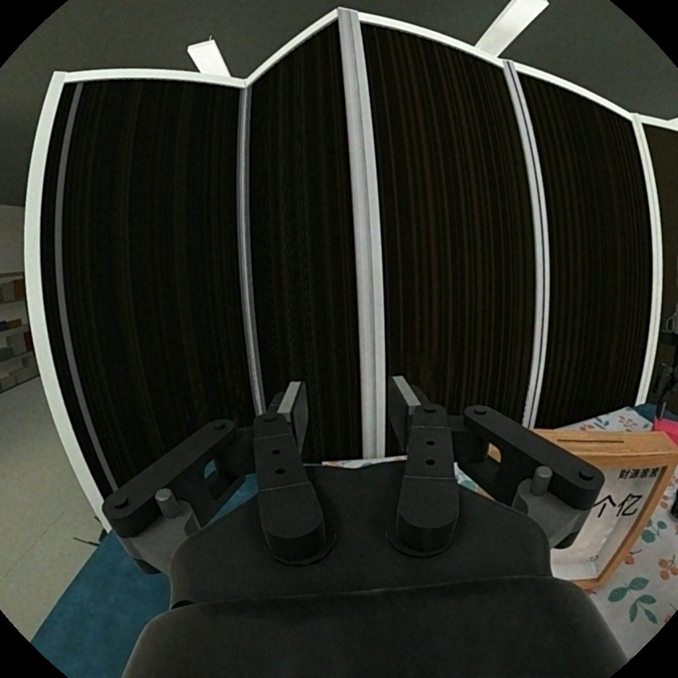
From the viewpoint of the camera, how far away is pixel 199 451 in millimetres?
82

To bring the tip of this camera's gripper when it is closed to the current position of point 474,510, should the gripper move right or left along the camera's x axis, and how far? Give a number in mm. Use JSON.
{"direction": "right", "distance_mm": 26}

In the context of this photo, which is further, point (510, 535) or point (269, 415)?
point (269, 415)

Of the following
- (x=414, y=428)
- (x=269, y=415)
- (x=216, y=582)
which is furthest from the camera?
(x=269, y=415)

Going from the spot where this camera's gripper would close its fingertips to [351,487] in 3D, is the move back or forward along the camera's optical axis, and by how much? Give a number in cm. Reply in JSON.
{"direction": "back", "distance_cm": 7.7}

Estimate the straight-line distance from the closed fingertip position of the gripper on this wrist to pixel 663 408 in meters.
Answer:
0.616

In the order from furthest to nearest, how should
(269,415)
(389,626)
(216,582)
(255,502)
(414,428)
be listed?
(269,415), (414,428), (255,502), (216,582), (389,626)

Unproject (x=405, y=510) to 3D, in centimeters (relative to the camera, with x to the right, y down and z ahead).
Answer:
(1.3, 3.2, 4.9)

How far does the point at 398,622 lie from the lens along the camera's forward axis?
16 millimetres

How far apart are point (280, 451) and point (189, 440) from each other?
0.122 feet

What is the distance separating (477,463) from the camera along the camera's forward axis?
0.320ft

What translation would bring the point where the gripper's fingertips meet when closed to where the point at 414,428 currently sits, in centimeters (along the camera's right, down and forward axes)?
(1.8, -0.4, -6.2)

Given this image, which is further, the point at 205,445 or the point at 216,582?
the point at 205,445

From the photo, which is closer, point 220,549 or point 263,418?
point 220,549

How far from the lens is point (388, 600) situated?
0.018m

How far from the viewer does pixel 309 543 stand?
0.149 feet

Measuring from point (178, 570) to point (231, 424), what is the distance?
0.206ft

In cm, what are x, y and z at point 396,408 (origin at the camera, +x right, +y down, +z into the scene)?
(2.6, 3.1, 12.8)

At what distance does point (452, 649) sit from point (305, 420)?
13.3 centimetres

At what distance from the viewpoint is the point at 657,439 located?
165 millimetres

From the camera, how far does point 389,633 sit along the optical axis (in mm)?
15

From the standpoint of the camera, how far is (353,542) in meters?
0.051

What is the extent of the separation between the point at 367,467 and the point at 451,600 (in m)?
0.062

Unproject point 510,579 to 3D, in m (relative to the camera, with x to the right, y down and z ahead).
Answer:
(0.017, 0.025, 0.020)

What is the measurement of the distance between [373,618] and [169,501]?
67 millimetres

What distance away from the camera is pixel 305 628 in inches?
0.62
